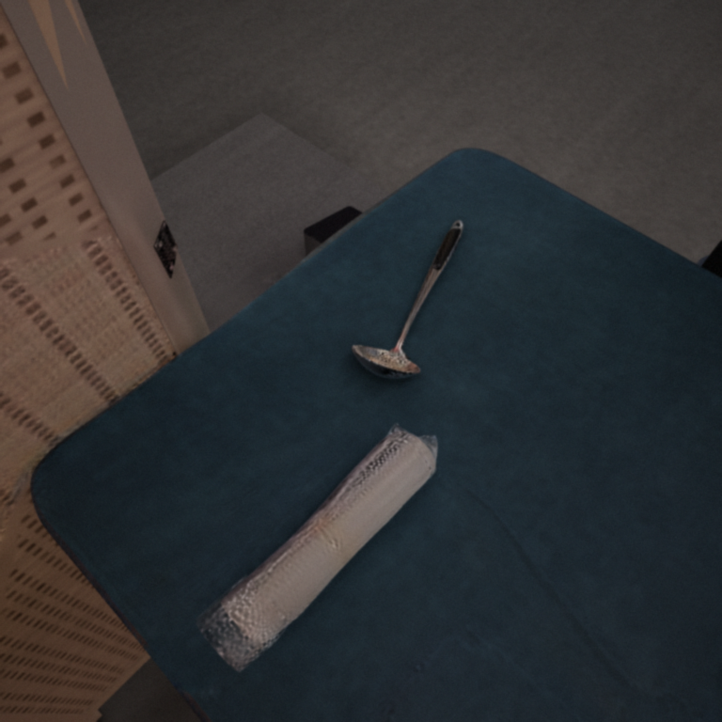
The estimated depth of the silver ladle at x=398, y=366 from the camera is 618 mm.
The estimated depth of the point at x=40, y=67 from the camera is 368 mm.
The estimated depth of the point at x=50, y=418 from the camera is 543 mm.
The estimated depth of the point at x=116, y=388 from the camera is 591 mm.
